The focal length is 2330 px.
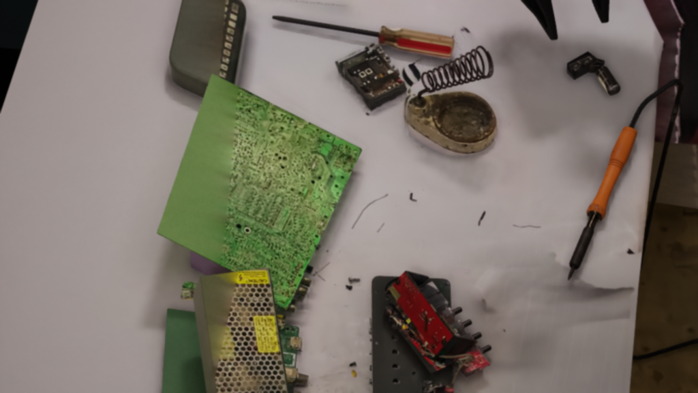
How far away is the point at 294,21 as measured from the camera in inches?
105.74

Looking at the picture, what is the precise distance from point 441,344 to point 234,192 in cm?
28.0

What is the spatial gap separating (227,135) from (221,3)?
22.6 cm

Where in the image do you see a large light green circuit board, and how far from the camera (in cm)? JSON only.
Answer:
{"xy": [268, 207], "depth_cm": 247.4}

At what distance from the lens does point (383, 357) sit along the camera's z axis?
7.936 feet

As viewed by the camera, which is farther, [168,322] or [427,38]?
[427,38]

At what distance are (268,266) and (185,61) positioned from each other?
0.308 m

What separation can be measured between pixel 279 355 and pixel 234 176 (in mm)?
242

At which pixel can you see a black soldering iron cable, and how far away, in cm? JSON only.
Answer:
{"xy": [655, 194], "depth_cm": 282.9}

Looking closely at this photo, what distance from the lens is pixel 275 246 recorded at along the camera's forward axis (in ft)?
8.032

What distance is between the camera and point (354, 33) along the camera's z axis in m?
2.678

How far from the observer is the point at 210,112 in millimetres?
2518

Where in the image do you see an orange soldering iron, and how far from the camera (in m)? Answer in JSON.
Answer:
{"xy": [610, 177], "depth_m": 2.555}

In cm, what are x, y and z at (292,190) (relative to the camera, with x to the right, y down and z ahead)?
(-6.0, -0.7, 249.5)

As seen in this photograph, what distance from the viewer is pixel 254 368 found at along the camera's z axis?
91.09 inches

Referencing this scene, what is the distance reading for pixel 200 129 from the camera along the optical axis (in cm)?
250.1

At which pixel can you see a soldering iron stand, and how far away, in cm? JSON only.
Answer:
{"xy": [469, 132], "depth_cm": 260.2}

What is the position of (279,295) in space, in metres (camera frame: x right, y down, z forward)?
(-0.072, 0.102, 2.416)

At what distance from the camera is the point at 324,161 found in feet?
8.299

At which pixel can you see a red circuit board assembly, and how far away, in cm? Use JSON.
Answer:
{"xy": [438, 325], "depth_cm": 239.0}

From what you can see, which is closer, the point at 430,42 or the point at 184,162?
the point at 184,162

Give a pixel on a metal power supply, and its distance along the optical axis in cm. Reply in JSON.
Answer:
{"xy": [245, 364], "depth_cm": 231.3}

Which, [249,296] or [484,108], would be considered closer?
[249,296]
